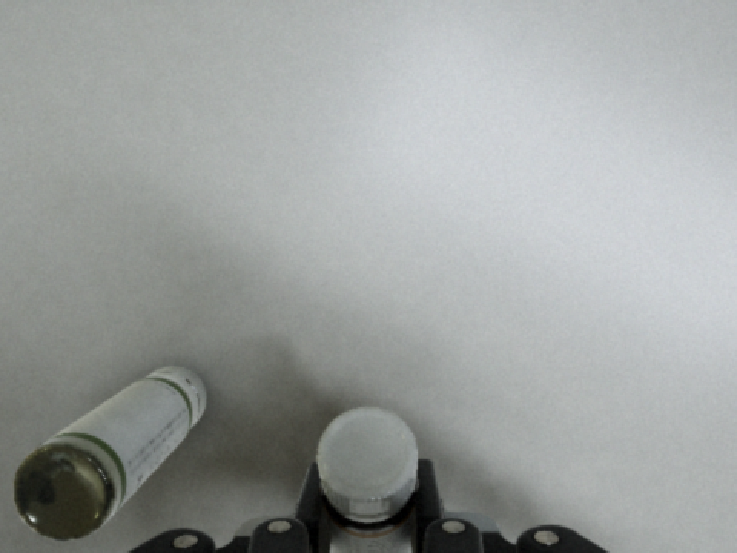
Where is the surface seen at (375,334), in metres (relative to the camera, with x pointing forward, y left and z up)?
(0.226, -0.002, -0.020)

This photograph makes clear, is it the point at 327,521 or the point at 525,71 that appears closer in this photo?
the point at 327,521

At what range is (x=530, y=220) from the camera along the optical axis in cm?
22.0

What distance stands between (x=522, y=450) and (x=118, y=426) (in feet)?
0.44

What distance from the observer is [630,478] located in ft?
0.75

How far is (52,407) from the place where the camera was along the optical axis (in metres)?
0.23

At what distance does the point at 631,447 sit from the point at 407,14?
165 millimetres

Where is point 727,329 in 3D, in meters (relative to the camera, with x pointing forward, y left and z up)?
(0.221, -0.122, -0.018)

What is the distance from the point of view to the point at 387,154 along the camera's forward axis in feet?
0.72

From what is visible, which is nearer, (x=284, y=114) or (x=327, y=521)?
(x=327, y=521)

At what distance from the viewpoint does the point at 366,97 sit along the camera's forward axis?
218mm

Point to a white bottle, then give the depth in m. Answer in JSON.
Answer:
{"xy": [108, 456], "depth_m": 0.156}

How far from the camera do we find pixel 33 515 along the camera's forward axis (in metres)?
0.15

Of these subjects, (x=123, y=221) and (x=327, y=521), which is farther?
(x=123, y=221)

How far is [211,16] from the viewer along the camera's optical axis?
218 mm

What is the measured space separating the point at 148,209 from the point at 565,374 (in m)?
0.15

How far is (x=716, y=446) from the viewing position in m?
0.23

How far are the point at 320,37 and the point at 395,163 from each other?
0.157 ft
